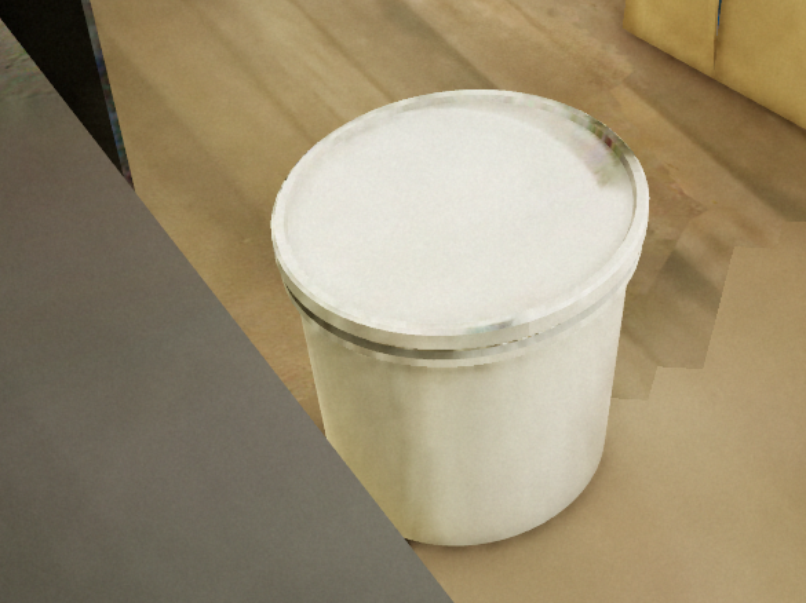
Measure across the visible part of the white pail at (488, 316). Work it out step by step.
Real span ≈ 26.9 cm
Opposite edges: (425, 95), (547, 520)
Span in pixels = √((547 - 425)² + (520 - 95)²) = 442 px
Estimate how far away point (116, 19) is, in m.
1.35
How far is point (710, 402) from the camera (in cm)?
104.6
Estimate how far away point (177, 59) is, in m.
1.31
